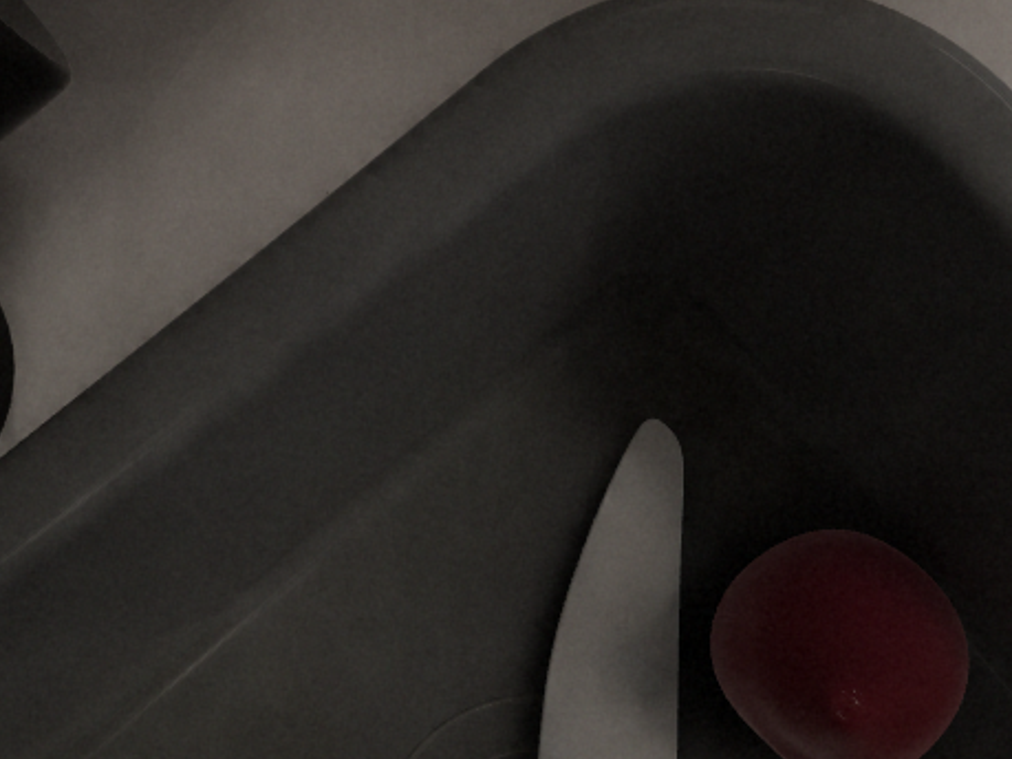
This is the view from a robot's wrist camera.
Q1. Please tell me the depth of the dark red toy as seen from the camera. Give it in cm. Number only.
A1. 13.2

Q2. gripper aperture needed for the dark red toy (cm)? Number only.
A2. 4.0

